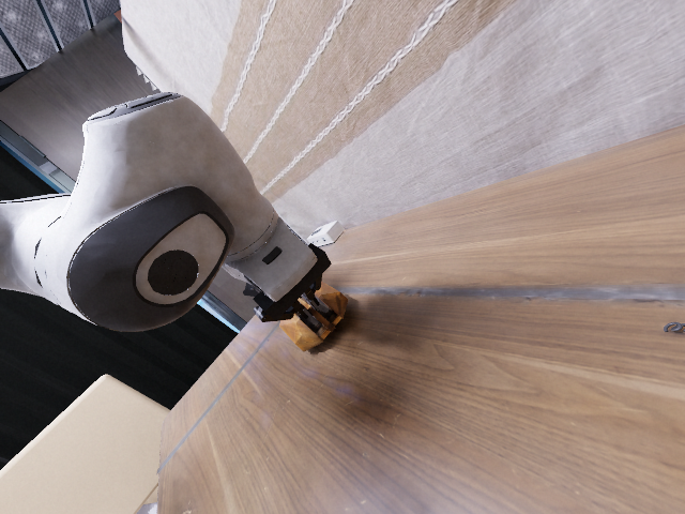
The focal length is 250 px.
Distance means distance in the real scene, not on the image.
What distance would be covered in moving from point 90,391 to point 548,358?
4.348ft

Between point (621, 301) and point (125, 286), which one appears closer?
point (125, 286)

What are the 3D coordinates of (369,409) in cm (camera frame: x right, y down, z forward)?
(3.1, 17.6, 28.8)

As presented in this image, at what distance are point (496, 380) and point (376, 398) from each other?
0.431ft

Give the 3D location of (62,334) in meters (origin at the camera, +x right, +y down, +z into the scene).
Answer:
(-1.507, 0.418, 1.347)

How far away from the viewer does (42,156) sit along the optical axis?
1.400 meters

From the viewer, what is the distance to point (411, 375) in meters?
0.286

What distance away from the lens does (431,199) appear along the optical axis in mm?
584

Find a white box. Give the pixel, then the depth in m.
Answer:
(331, 232), 0.831 m

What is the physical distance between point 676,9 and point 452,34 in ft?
0.710

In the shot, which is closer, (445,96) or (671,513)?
(671,513)

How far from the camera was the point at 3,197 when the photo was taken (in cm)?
126.5

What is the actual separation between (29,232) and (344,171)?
0.576m

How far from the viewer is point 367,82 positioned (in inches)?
18.31

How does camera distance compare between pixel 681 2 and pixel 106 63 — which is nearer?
pixel 681 2

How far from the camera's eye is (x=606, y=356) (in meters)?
0.191

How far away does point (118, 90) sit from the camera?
4.743 feet

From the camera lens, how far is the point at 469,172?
48.8 cm
